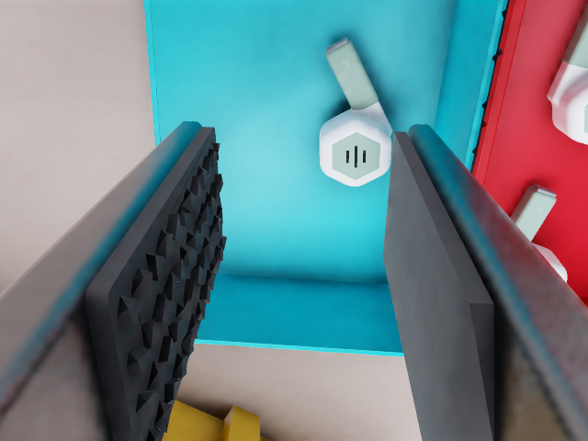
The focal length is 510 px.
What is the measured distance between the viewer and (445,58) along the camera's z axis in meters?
0.12

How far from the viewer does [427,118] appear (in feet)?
0.41

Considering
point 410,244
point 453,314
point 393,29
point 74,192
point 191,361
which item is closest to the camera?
point 453,314

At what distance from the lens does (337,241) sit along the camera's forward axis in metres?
0.14

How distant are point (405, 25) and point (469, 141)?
3.5cm

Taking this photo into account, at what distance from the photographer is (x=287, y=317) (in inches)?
5.24

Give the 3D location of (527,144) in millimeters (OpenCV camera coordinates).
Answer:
(58, -19, 128)

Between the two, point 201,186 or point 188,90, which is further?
point 188,90

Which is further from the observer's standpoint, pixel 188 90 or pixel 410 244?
pixel 188 90

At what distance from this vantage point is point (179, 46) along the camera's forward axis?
0.12m

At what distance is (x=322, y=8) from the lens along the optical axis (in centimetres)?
11.6

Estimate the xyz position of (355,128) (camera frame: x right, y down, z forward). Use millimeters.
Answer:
(14, -21, 115)

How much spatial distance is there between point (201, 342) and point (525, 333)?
9.7cm

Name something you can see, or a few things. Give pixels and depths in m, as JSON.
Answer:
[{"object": "earbud", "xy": [360, 156], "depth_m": 0.118}]

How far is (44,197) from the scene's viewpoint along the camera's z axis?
5.65 inches

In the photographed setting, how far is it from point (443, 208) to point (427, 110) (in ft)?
0.24

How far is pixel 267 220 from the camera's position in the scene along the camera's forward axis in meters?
0.14
